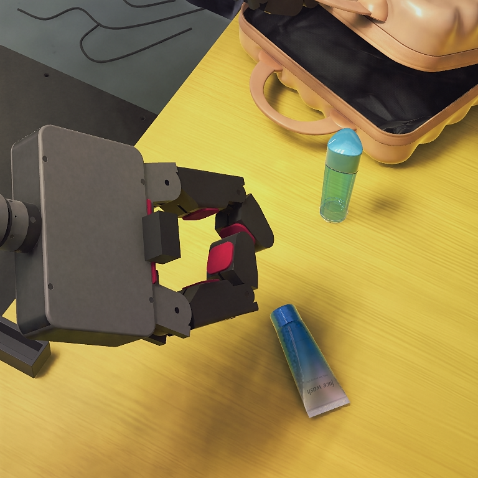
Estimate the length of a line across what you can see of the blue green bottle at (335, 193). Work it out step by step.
Real span ≈ 3.5 cm
Edges: (321, 190), (350, 196)
Span in pixels = √((350 - 321)² + (196 - 190)²) = 30 px
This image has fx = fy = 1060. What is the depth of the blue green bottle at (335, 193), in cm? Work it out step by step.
Distance = focal length · real span / span in pixels = 1060 · 3.5 / 30 = 123.7 cm
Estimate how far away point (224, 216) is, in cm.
106.1
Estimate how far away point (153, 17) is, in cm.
253.6
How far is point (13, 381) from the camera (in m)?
1.170
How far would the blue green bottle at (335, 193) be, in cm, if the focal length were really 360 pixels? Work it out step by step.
Distance = focal length · real span / span in pixels = 360 · 3.5 / 30 = 42.0 cm
